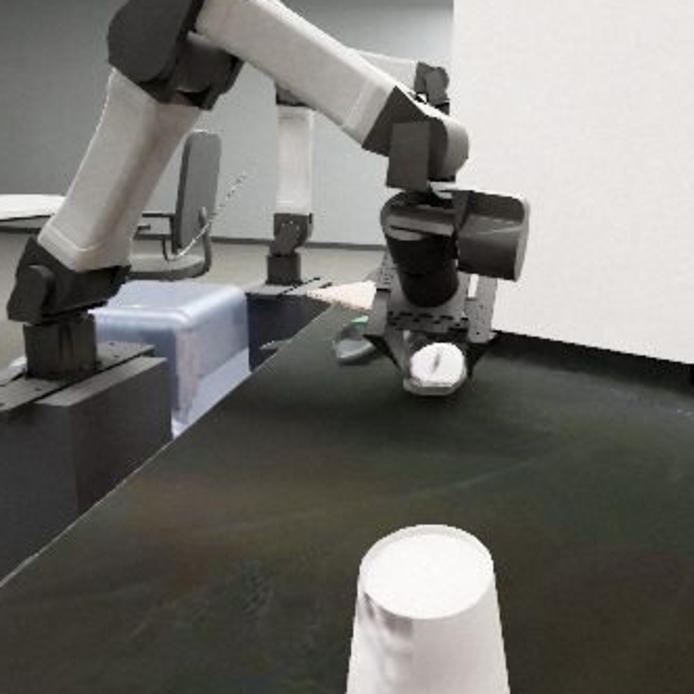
- depth check: the white computer mouse at (429,366) beyond point (172,42)?
- yep
- Depth order question: does the white cabinet at (651,197) come after point (611,632) going away from the camera?
- yep
- How much distance separates the camera from point (573,51)?
- Around 0.531 m.
- For point (661,312) and point (419,661), how much farther from the camera is the first?
- 0.338 m more distance.
- depth of point (496,224)
- I'd say 0.415 m.
